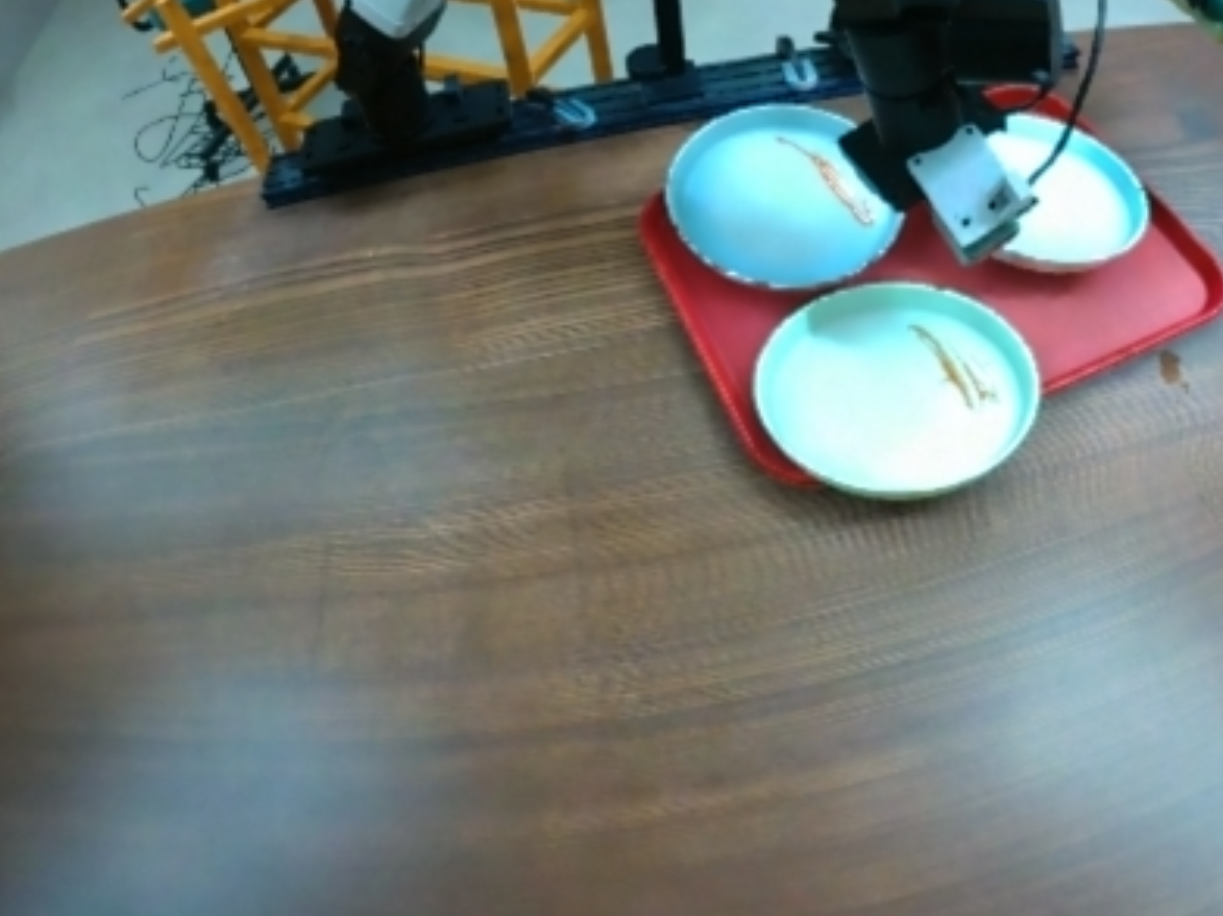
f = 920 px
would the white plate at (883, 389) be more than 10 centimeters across yes
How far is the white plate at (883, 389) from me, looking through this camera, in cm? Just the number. 60.3
